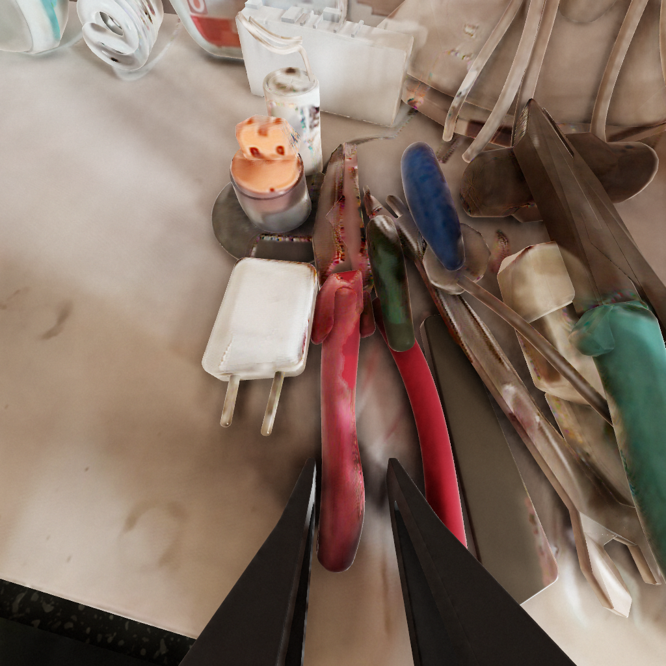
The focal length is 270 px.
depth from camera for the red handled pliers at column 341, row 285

Around 0.132 metres.

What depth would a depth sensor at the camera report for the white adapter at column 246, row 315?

Around 0.124 metres.

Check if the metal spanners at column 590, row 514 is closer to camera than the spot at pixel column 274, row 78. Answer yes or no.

Yes.

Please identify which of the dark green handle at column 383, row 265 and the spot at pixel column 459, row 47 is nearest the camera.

The dark green handle at column 383, row 265.

